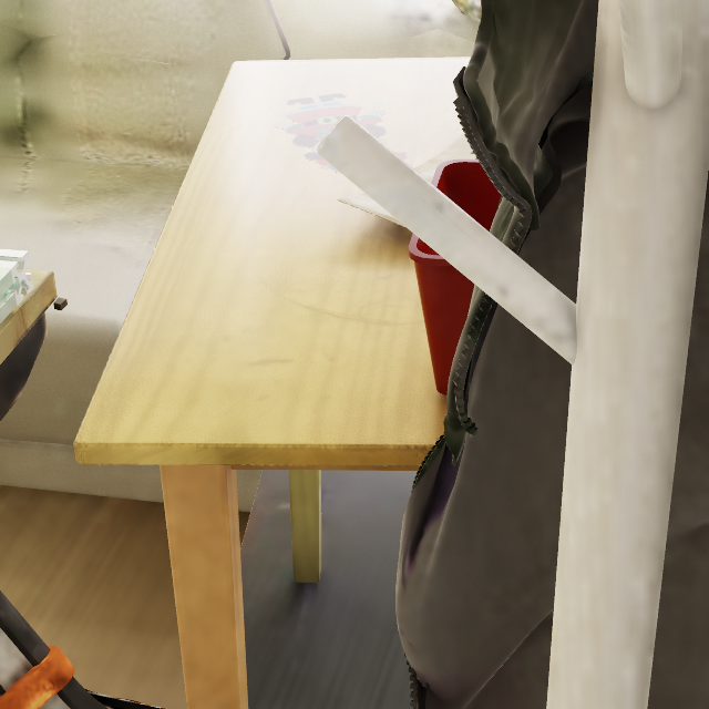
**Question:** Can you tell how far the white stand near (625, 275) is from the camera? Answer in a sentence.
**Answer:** Seen from the camera, the white stand near (625, 275) lies at a depth of 53.4cm.

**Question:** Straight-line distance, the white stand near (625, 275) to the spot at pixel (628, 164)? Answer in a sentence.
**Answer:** The white stand near (625, 275) and the spot at pixel (628, 164) are 3.9cm apart.

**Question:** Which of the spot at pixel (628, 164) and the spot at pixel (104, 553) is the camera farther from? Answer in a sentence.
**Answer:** When the spot at pixel (628, 164) and the spot at pixel (104, 553) are compared by camera distance, the farther is the spot at pixel (104, 553).

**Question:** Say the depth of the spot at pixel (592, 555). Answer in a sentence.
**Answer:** The spot at pixel (592, 555) has a depth from the camera of 59.2cm.

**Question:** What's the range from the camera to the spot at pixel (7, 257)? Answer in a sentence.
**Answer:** The spot at pixel (7, 257) has a depth from the camera of 148.7cm.

